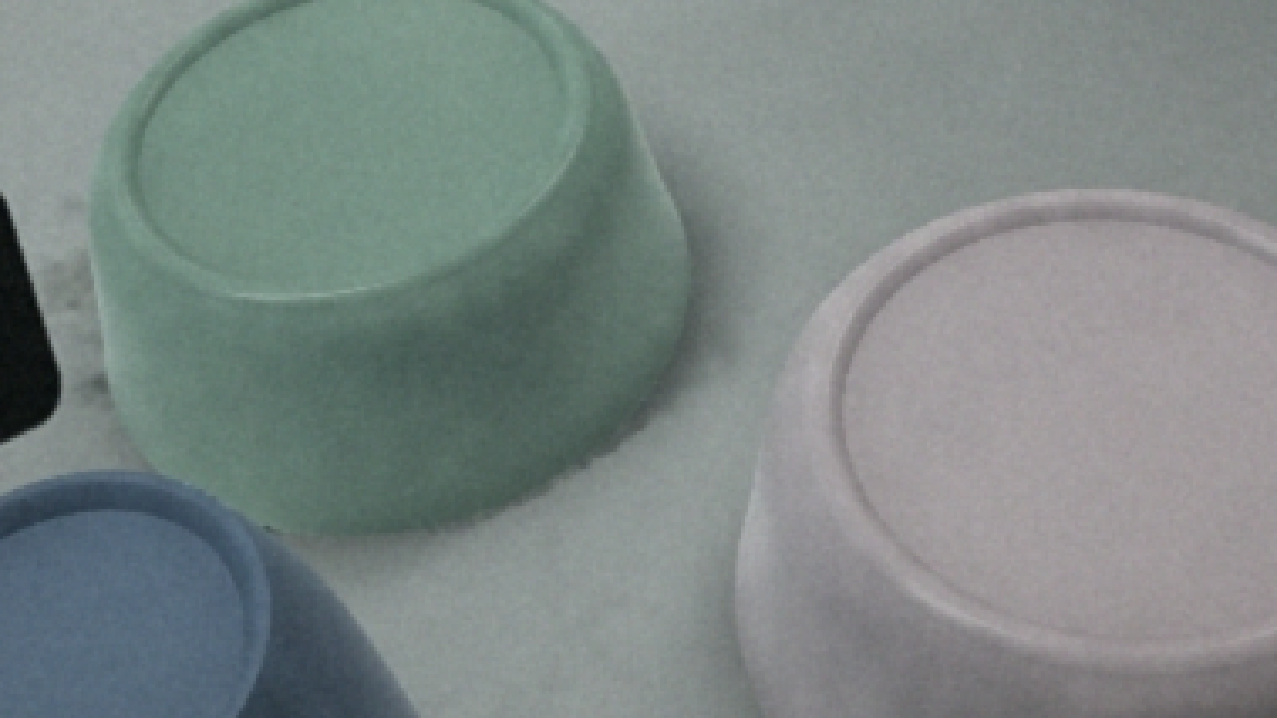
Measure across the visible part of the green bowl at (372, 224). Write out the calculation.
Physical size ≈ 10.5 cm
Edges: (104, 359), (646, 143)
Size in pixels = √((646 - 104)² + (359 - 143)²) = 583 px
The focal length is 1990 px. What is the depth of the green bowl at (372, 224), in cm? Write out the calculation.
Depth = focal length · physical size / size in pixels = 1990 · 10.5 / 583 = 35.8 cm
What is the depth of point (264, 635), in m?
0.21
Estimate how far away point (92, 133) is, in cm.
44.1
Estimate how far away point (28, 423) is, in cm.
16.3
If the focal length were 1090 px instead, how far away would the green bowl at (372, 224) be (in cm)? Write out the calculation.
Depth = focal length · physical size / size in pixels = 1090 · 10.5 / 583 = 19.6 cm
